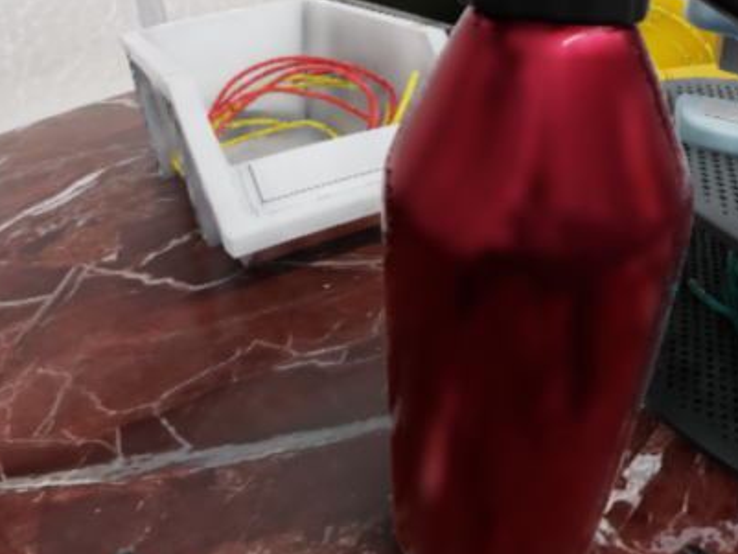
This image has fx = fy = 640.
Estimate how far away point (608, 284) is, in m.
0.082
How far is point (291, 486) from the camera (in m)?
0.170
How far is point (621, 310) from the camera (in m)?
0.086
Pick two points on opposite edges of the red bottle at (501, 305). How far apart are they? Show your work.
Physical size ≈ 4.6 cm
Edge pixels: (384, 305), (671, 305)
Apparent size = 671 − 384 = 287 px
